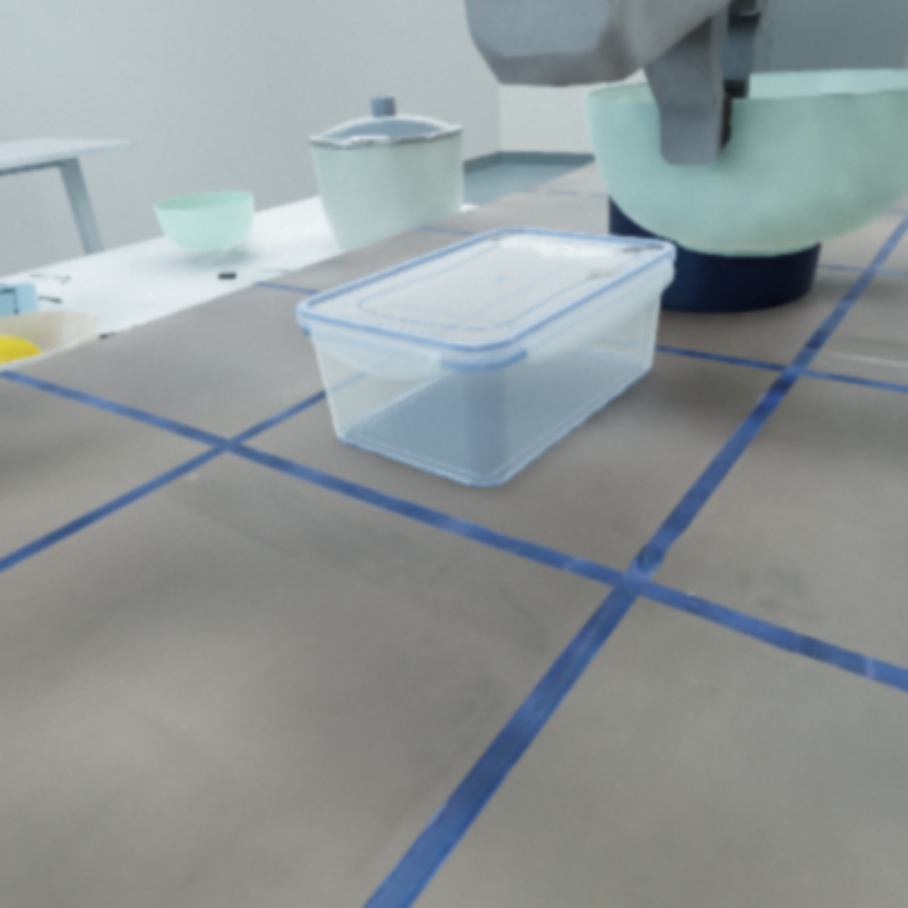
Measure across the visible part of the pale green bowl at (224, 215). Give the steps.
Real size ≈ 13.7 cm
Edge pixels: (158, 221), (253, 221)
Size in the image = 253 − 158 = 95 px
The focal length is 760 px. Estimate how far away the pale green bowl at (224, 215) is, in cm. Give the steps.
Depth = focal length × real size ÷ size in the image = 760 × 13.7 ÷ 95 = 109.6 cm
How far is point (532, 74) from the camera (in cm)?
16.1
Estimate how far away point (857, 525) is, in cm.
31.8
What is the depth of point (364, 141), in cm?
102.0
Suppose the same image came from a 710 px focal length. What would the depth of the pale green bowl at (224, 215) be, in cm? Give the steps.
Depth = focal length × real size ÷ size in the image = 710 × 13.7 ÷ 95 = 102.4 cm
